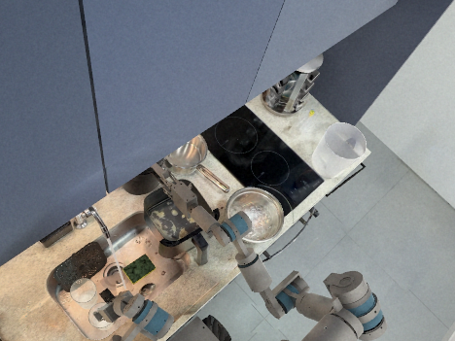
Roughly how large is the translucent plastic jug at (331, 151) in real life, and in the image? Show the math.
Physical size ≈ 22.4 cm
Edge pixels: (314, 167), (358, 130)
Size in the image = √((358 - 314)² + (167 - 130)²) = 57 px
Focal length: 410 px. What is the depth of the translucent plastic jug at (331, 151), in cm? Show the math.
Distance from the camera = focal length · physical size / size in the image = 410 · 22.4 / 57 = 161.1 cm
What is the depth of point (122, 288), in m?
1.535
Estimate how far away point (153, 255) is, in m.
1.605
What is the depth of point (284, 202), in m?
1.611
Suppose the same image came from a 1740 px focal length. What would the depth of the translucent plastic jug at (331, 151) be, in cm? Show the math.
Distance from the camera = focal length · physical size / size in the image = 1740 · 22.4 / 57 = 683.8 cm
